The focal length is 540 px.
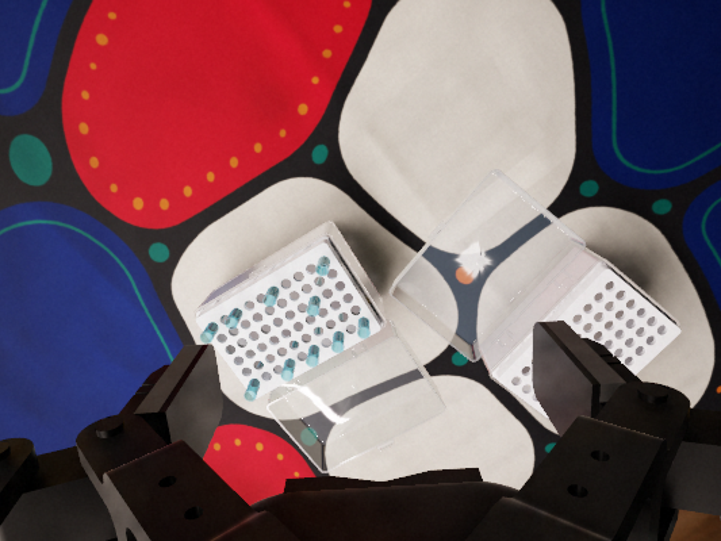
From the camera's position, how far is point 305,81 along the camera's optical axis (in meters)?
0.394

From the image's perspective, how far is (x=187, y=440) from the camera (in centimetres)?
11.9

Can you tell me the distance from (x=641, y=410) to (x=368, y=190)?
337 millimetres

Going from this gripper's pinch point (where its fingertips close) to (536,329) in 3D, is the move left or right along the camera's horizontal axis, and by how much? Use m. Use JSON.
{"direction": "right", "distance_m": 0.042}

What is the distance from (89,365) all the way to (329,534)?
45.5cm

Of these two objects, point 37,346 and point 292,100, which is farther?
point 37,346

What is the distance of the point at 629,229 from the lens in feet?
1.405

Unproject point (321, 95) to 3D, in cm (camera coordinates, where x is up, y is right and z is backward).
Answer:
(12.9, -2.9, -39.7)

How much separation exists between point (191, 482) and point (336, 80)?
0.360m

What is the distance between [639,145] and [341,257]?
0.240 meters

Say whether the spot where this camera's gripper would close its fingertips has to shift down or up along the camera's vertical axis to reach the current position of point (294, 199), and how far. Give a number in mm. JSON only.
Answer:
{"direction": "up", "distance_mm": 80}

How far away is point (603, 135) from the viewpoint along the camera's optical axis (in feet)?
1.334

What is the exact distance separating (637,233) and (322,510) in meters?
0.422

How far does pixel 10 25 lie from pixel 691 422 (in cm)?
46.7

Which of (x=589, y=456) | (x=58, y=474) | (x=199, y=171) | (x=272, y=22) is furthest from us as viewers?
(x=199, y=171)

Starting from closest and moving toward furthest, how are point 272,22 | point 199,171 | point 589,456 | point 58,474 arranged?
point 589,456
point 58,474
point 272,22
point 199,171

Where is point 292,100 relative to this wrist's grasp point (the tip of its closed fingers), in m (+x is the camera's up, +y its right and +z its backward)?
(0.150, -0.054, -0.246)

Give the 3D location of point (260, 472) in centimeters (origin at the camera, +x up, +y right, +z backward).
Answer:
(-18.7, -9.3, -49.7)

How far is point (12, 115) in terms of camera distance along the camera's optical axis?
0.401 meters

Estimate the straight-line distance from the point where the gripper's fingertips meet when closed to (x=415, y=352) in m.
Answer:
0.314

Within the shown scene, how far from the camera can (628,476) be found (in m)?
0.072

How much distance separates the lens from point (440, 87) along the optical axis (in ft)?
1.298

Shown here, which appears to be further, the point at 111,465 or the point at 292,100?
the point at 292,100

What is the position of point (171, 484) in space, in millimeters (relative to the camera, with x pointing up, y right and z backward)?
(-31, -28, -79)

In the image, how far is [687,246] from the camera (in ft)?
1.419

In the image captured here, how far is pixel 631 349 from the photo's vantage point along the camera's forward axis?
39.4 centimetres
